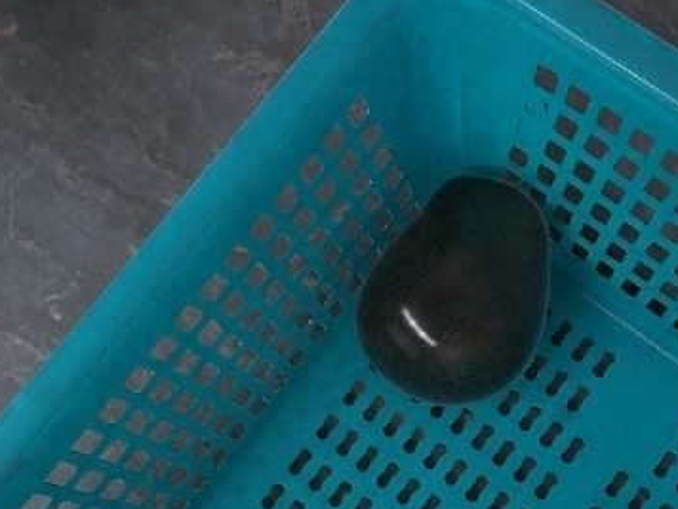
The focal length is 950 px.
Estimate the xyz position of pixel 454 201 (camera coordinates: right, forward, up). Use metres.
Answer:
(0.037, 0.297, 0.016)

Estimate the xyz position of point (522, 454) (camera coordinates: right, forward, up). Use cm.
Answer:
(6.3, 31.8, -6.8)

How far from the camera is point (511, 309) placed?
282 mm

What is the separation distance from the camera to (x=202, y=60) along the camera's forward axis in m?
0.379

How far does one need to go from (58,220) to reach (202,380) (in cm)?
8.5

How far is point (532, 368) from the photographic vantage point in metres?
0.330

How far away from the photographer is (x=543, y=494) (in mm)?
319

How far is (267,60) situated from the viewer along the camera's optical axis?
0.375 m

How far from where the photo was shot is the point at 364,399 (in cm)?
33.0

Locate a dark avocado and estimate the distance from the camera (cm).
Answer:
(433, 315), 27.8 cm

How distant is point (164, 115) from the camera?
0.375 m

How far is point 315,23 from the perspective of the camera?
1.235 ft
